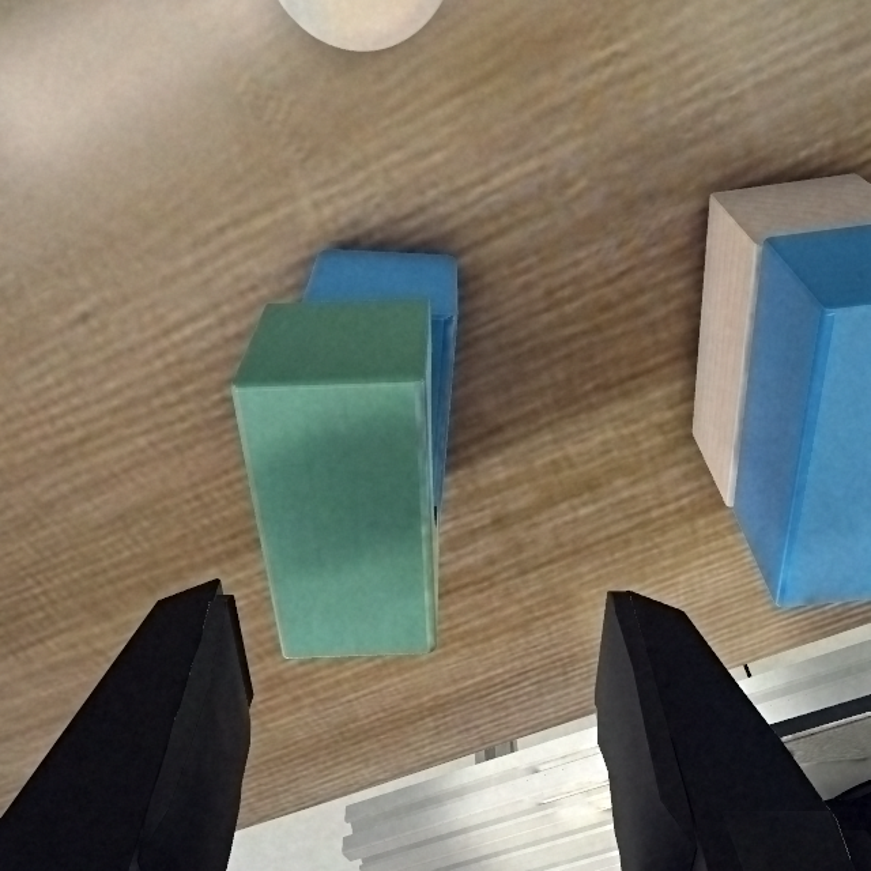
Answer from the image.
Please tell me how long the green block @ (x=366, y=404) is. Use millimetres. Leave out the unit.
67
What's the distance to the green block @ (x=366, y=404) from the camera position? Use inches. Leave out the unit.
5.1
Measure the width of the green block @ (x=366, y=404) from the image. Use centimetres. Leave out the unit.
3.0
